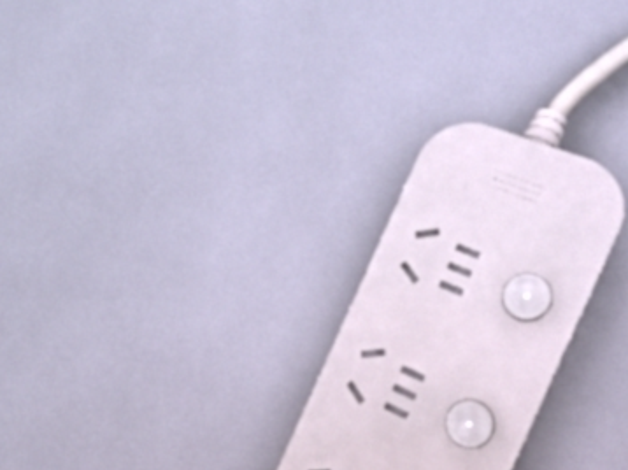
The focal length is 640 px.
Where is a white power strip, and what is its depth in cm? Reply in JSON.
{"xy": [460, 293], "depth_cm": 20.1}
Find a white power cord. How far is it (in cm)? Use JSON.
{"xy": [614, 62], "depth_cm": 21.0}
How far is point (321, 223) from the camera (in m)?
0.248
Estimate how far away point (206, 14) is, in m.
0.270
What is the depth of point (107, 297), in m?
0.267
